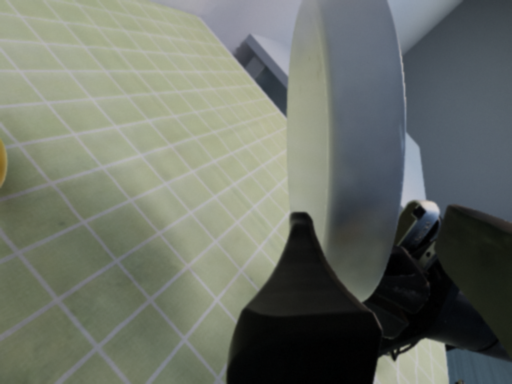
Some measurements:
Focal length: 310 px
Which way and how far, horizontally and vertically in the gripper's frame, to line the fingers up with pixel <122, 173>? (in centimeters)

left: 16.5 centimeters, then down: 4.3 centimeters

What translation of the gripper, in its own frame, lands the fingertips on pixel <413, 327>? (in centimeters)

right: 7.4 centimeters, then down: 12.5 centimeters, then forward: 6.0 centimeters

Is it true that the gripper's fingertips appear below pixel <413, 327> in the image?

no

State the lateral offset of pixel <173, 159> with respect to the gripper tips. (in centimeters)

left: 13.2 centimeters

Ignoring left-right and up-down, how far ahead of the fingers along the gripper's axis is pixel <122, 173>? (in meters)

approximately 0.170 meters

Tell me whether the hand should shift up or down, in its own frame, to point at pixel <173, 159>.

down

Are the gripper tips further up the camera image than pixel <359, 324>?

yes

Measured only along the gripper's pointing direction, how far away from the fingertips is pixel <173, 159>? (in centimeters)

approximately 23.2 centimeters

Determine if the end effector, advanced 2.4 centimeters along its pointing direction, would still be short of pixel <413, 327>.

yes

